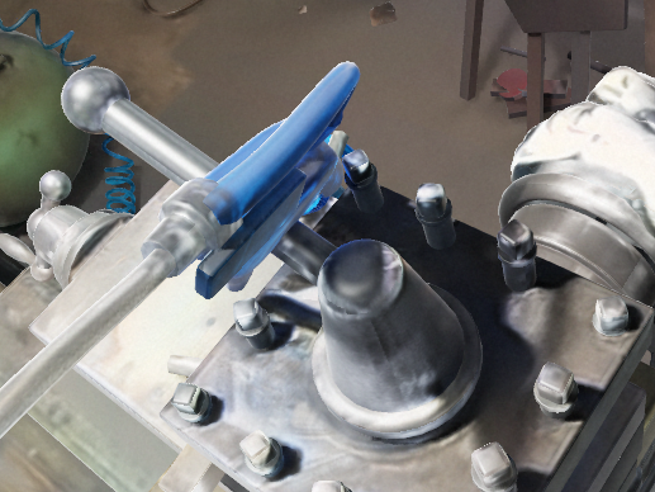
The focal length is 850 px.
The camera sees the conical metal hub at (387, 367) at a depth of 28.1 cm.
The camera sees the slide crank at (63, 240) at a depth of 53.3 cm.
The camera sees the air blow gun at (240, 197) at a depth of 21.4 cm.
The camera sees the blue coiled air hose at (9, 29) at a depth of 159.2 cm.
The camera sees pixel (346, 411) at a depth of 30.5 cm.
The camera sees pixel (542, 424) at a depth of 29.7 cm.
